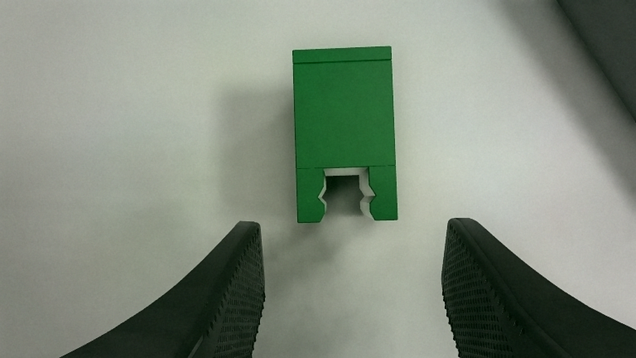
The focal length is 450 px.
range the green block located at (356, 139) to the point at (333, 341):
8.3 cm
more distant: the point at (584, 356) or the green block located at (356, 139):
The green block located at (356, 139)
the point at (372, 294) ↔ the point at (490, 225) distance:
5.1 cm
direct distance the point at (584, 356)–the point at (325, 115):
8.6 cm
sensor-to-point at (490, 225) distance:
16.9 cm
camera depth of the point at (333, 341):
16.9 cm
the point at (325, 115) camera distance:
12.8 cm
